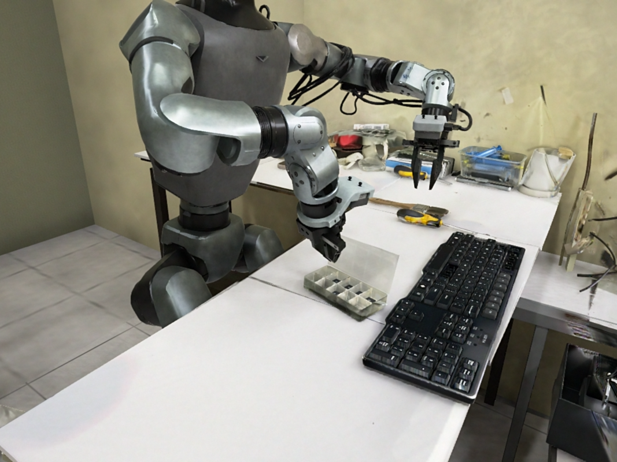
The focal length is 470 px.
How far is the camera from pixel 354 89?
2.973 feet

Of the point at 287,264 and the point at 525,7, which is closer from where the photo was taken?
the point at 287,264

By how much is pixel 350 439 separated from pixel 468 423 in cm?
108.2

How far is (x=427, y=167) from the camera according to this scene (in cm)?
125.5

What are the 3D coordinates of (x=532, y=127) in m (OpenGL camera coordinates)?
(0.575, 0.266, -1.182)

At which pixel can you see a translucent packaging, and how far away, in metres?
(367,139), 1.362 metres

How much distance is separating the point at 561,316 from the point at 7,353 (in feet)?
5.77

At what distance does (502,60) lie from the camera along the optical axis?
3.852 ft

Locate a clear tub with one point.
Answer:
(509, 170)

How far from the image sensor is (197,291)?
2.542ft

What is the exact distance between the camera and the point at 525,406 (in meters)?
1.09

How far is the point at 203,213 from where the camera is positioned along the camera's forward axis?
0.82 m

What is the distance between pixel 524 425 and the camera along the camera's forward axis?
4.535 ft

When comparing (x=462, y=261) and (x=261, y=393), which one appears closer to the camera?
(x=261, y=393)

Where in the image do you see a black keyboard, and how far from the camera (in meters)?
(427, 343), 0.585 meters

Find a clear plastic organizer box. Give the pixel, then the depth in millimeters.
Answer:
[383, 262], 687 millimeters

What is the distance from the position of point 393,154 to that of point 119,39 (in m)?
1.41

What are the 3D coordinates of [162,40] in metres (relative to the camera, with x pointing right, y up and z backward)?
(-0.160, 0.210, -0.521)

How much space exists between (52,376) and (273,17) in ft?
4.56

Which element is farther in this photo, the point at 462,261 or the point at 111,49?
the point at 111,49

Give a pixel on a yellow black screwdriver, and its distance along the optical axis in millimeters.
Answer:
(414, 216), 965 millimeters

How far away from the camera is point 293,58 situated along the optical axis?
78.5 centimetres
